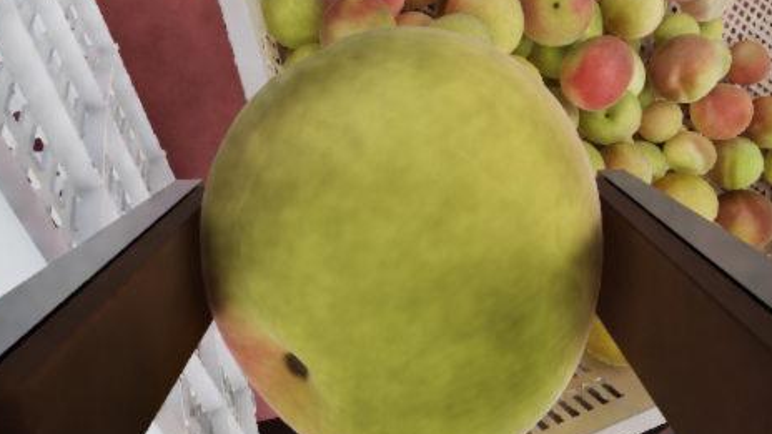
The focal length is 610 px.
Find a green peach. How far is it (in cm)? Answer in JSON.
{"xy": [450, 220], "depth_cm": 5.6}
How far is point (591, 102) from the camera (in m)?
0.475
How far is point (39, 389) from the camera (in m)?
0.040
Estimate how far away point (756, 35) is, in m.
0.676
